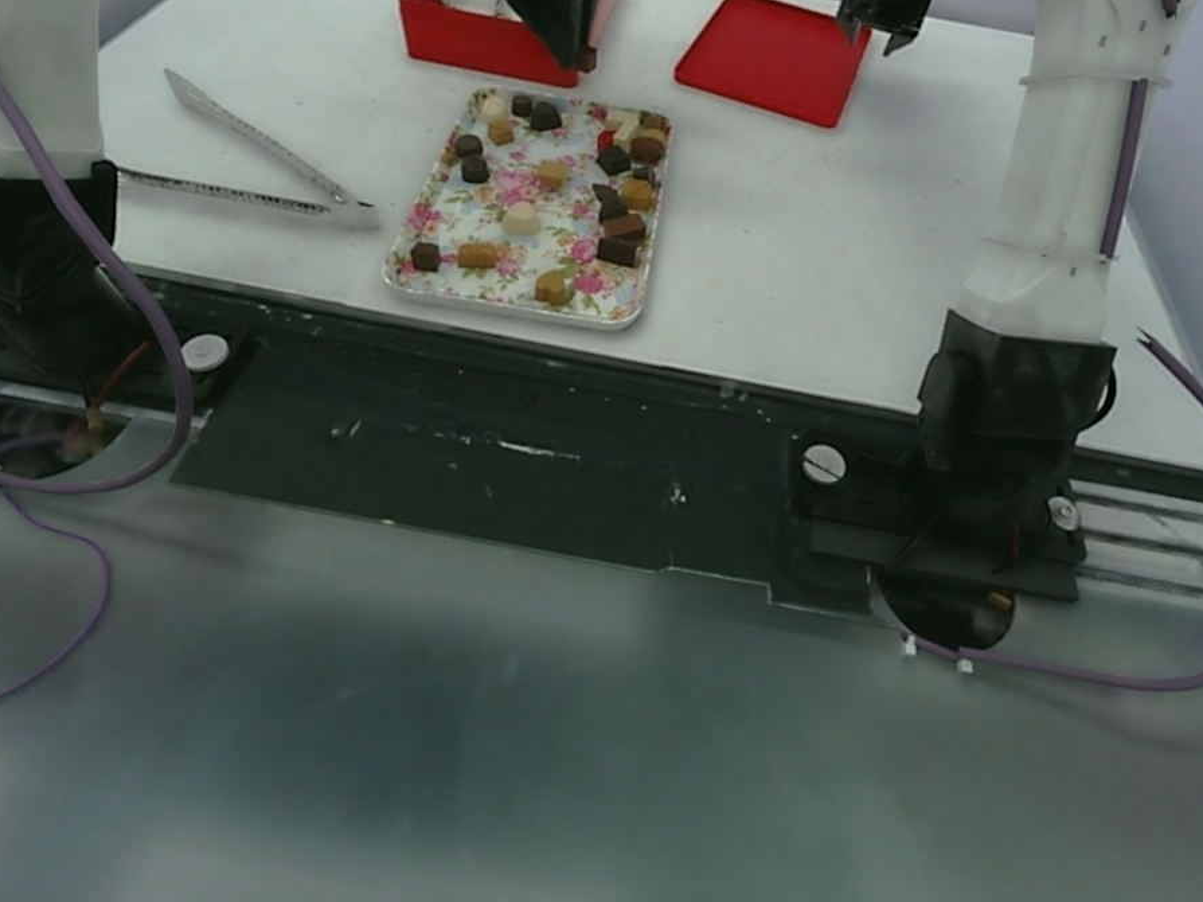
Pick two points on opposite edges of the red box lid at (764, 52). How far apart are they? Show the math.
Real size ≈ 20.5 cm
Endpoints: (698, 32), (854, 80)
Size in the image = √((854 - 698)² + (80 - 32)²) = 163 px
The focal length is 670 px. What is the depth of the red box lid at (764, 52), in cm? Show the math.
Depth = focal length × real size / size in the image = 670 × 20.5 / 163 = 84.3 cm
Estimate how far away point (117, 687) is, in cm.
36.4
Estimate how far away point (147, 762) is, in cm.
34.6
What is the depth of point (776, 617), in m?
0.42
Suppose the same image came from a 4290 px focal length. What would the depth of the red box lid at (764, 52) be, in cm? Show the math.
Depth = focal length × real size / size in the image = 4290 × 20.5 / 163 = 539.5 cm
